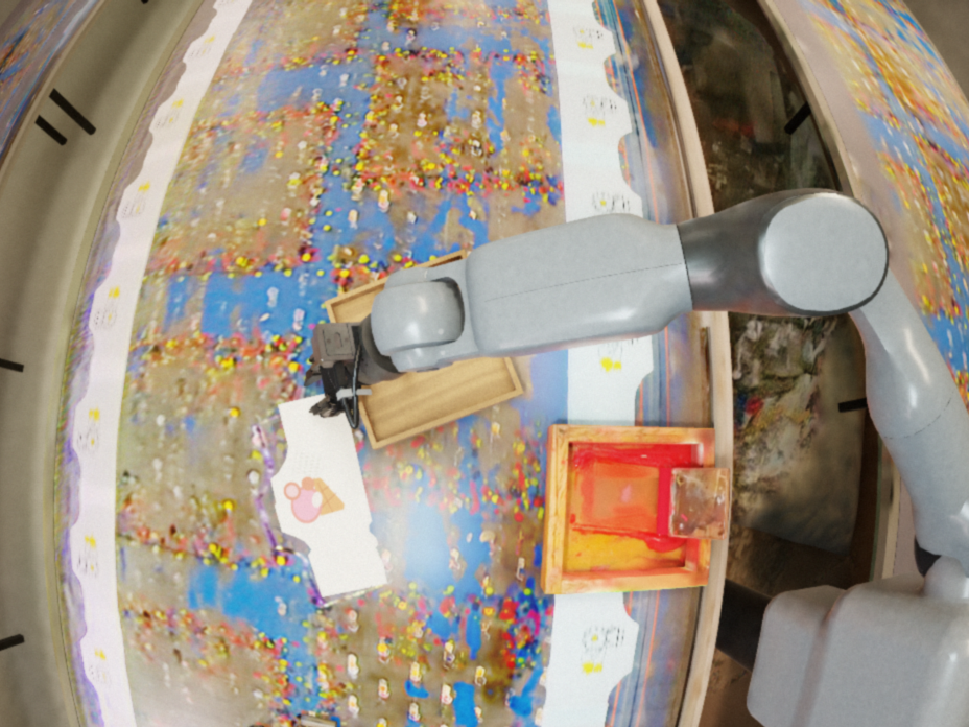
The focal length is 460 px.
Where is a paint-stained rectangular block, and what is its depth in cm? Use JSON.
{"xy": [699, 500], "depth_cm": 59.9}
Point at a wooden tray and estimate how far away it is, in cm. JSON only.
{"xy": [396, 438], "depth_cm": 65.3}
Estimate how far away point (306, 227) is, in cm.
72.8
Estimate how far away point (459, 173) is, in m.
0.733
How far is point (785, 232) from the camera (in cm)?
22.9
